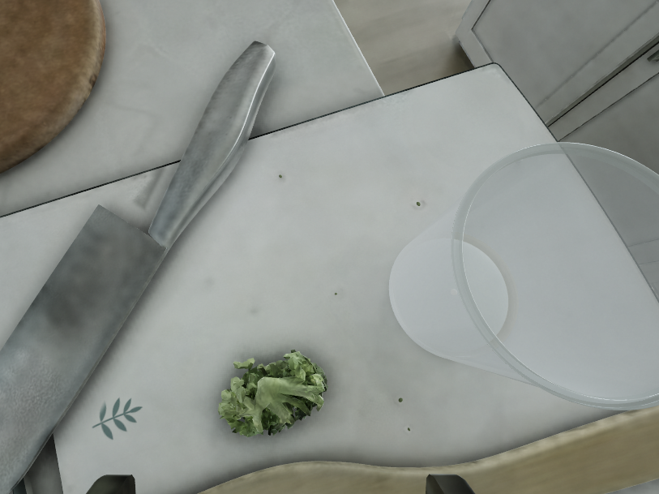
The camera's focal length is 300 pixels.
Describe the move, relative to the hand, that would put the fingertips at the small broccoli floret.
2 mm to the right; 10 mm up; 34 mm forward

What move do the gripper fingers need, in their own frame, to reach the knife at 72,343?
91 mm to the left; 16 mm up; 56 mm forward

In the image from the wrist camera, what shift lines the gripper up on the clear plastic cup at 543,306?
107 mm to the right; 33 mm up

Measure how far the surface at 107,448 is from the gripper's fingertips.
91 mm

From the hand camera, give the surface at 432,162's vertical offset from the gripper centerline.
99 mm up

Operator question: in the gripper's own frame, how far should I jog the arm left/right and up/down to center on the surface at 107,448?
73 mm to the left; 25 mm down

